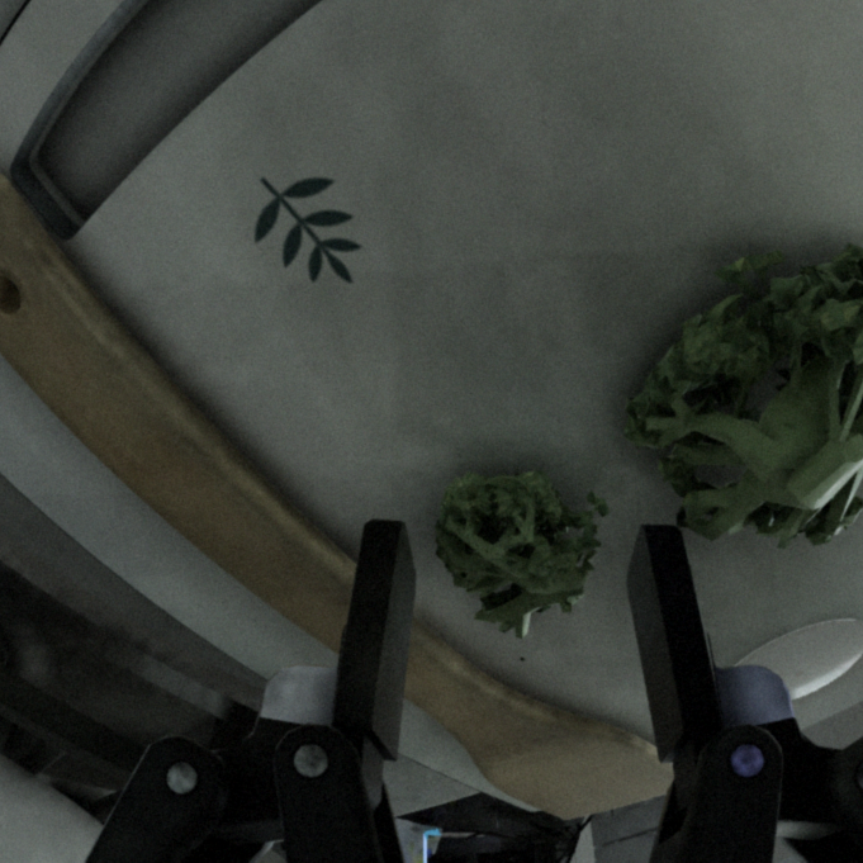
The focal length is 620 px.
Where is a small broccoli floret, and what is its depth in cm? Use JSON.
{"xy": [492, 508], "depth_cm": 9.8}
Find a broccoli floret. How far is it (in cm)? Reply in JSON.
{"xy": [799, 480], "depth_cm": 7.4}
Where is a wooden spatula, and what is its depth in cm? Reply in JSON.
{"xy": [252, 546], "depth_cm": 11.7}
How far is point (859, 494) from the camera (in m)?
0.128
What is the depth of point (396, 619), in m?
0.096
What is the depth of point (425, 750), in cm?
18.7
